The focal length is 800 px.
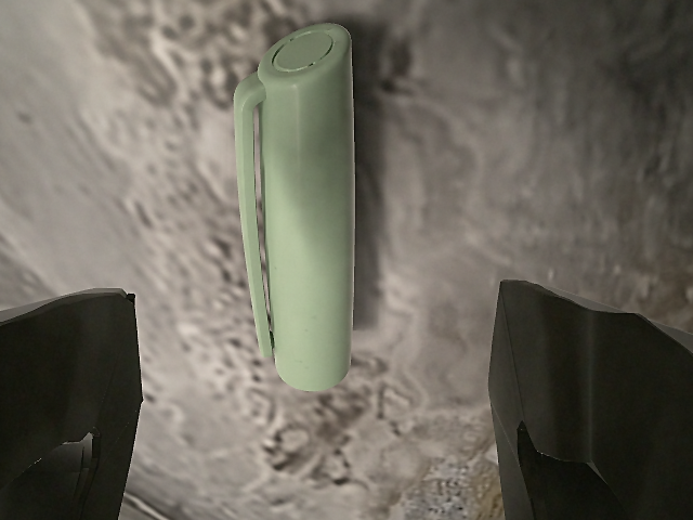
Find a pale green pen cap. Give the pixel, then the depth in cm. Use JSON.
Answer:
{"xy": [321, 147], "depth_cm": 9.9}

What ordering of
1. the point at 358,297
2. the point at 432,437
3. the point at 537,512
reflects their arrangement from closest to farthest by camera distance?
the point at 537,512 → the point at 358,297 → the point at 432,437

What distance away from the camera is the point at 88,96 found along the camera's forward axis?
108mm

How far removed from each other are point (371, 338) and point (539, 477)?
76mm

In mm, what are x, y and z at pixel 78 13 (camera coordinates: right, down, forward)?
(-34, -31, 101)

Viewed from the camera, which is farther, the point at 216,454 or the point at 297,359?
the point at 216,454

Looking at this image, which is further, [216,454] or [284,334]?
[216,454]

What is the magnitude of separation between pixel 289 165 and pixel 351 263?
0.022m

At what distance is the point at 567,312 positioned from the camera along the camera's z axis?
5.6cm

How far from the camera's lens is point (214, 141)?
113 mm

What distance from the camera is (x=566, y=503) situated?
0.065 meters

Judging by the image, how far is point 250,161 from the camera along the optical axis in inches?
4.01

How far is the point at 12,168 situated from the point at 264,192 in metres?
0.039

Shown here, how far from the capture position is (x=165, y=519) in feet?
0.589

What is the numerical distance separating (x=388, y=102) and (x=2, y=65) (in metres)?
0.052

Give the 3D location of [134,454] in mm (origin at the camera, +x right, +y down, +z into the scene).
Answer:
(-43, 40, 163)

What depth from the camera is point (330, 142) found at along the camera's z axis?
99mm

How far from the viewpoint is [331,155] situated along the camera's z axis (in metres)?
0.100
